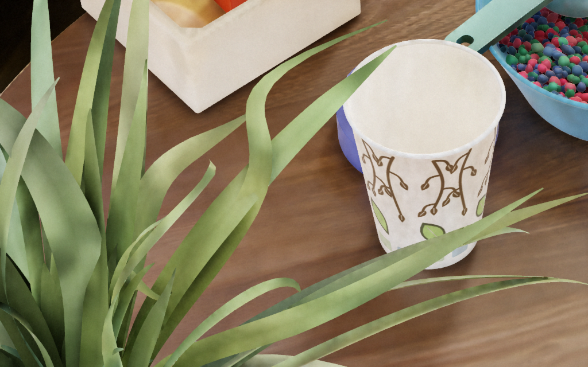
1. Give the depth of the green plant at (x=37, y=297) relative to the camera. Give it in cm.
Close to 86 centimetres.
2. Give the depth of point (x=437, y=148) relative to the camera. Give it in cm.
Close to 115 centimetres.
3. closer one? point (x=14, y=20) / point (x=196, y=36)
The nearer one is point (x=196, y=36).
